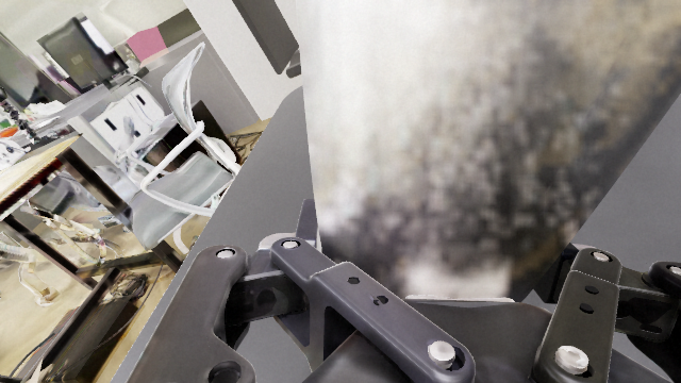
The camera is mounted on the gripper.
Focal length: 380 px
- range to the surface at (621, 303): 0.113 m
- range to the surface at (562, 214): 0.082 m
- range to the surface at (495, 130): 0.065 m
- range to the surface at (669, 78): 0.062 m
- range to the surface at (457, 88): 0.062 m
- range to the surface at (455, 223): 0.081 m
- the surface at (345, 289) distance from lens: 0.088 m
